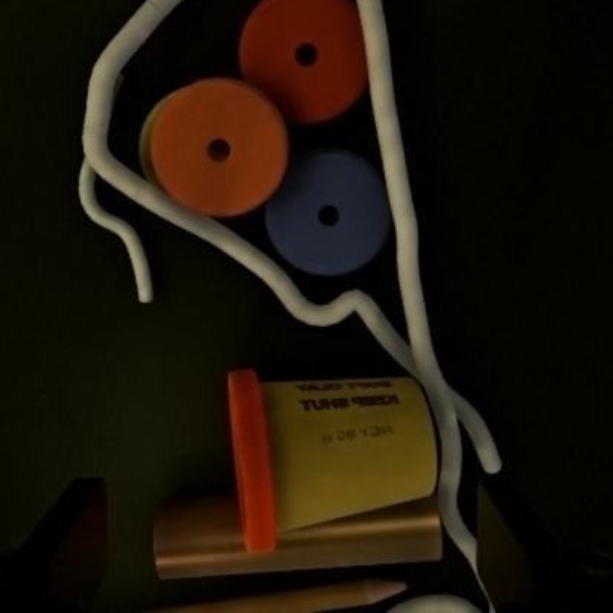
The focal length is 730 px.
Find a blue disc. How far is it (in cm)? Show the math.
Position in the image: (307, 179)
Edges: (299, 268), (362, 156)
Span in the image = sqrt((362 - 299)^2 + (268 - 156)^2) = 129 px
Physical span ≈ 3.7 cm
Depth = focal length * physical span / span in the image = 730 * 3.7 / 129 = 20.9 cm
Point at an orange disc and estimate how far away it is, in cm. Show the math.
Position in the image: (242, 167)
Edges: (219, 77), (219, 217)
Span in the image = 217 - 77 = 140 px
Physical span ≈ 3.7 cm
Depth = focal length * physical span / span in the image = 730 * 3.7 / 140 = 19.3 cm
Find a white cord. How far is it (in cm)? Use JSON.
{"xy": [446, 412], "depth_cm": 22.0}
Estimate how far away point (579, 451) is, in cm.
24.5
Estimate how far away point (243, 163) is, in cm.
19.5
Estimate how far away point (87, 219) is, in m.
0.222
